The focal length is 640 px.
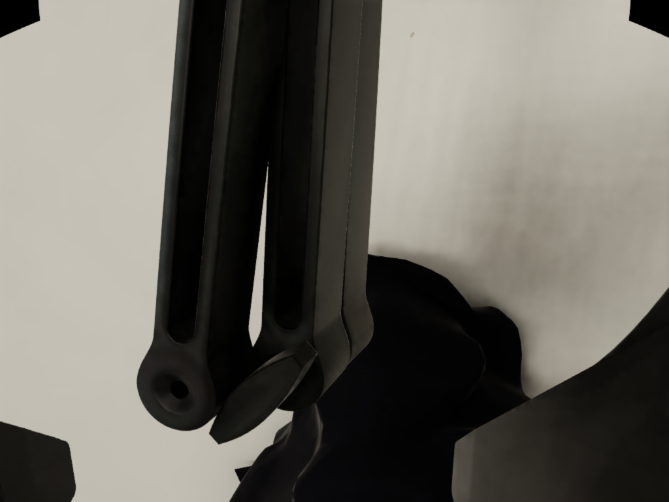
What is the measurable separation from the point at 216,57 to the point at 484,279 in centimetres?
26.2

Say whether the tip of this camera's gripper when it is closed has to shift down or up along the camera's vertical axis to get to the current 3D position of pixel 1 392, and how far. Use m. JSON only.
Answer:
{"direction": "down", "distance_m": 0.083}

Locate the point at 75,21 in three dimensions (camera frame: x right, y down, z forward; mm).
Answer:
(-184, -163, 456)

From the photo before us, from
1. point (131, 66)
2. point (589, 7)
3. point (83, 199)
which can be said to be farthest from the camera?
point (83, 199)

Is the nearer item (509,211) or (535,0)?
(535,0)

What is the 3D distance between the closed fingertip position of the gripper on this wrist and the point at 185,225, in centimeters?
7.3

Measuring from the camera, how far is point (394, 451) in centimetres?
29.7

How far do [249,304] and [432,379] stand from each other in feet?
0.48

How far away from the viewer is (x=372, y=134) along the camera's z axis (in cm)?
22.0

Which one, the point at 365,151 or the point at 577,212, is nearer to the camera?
the point at 365,151

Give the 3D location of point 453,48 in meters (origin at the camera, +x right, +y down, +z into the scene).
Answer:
(0.068, -0.116, 0.368)

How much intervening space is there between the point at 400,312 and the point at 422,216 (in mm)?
84

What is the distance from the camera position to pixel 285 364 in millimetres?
171

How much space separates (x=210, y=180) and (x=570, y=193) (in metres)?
0.26

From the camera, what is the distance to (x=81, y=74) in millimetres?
463

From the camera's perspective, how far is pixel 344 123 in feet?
0.62

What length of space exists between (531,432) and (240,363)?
4.80 inches

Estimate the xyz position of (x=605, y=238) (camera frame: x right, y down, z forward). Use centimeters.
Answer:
(15.2, -0.7, 36.0)

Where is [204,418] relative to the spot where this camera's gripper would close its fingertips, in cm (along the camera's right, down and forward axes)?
(-2.2, 0.6, 5.5)

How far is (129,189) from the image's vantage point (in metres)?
0.47

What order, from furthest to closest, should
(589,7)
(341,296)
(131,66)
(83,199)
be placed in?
1. (83,199)
2. (131,66)
3. (589,7)
4. (341,296)

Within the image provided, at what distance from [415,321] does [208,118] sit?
191 millimetres

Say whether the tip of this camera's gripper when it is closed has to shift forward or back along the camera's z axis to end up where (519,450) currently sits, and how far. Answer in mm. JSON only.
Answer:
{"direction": "back", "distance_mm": 40}

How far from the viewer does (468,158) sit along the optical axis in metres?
0.38

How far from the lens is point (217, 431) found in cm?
18.3

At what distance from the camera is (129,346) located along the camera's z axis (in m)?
0.50

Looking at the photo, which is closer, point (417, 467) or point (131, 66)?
point (417, 467)
